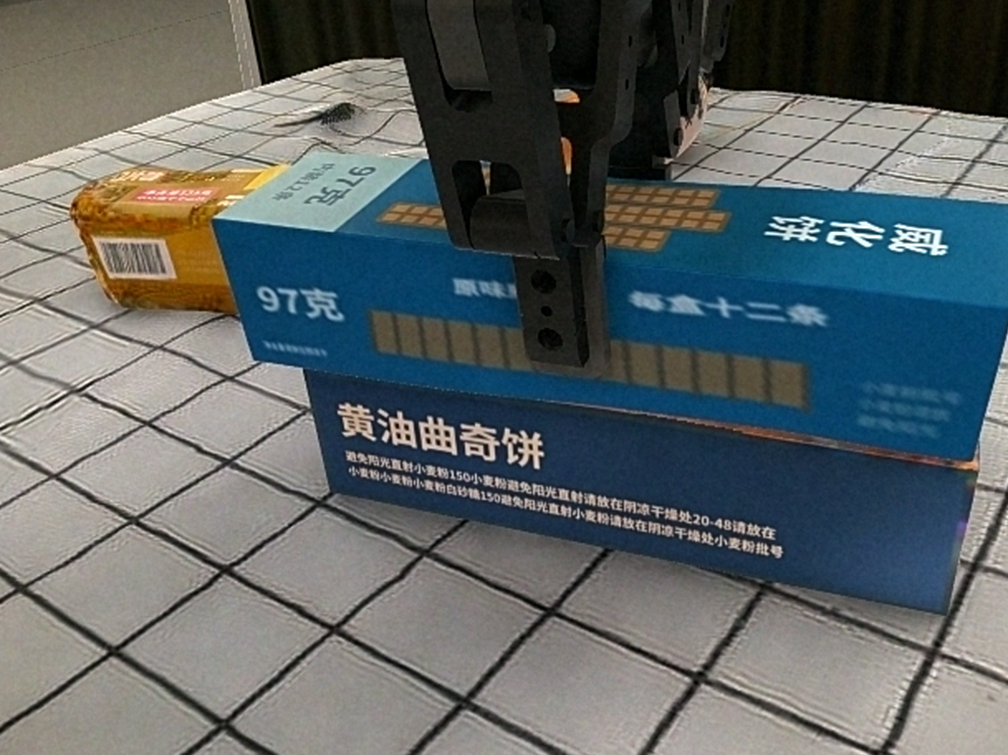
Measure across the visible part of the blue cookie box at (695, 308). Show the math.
Actual span ≈ 20.2 cm
Opposite edges: (225, 269), (1007, 334)
Span in pixels = √((1007 − 225)² + (334 − 269)²) = 785 px
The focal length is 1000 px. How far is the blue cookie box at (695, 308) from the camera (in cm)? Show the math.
Distance from the camera = focal length × actual span ÷ span in pixels = 1000 × 20.2 ÷ 785 = 25.7 cm
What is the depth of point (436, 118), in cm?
19.2
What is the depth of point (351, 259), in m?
0.261
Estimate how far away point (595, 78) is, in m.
0.222
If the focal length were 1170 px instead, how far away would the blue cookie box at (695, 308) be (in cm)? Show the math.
Distance from the camera = focal length × actual span ÷ span in pixels = 1170 × 20.2 ÷ 785 = 30.1 cm
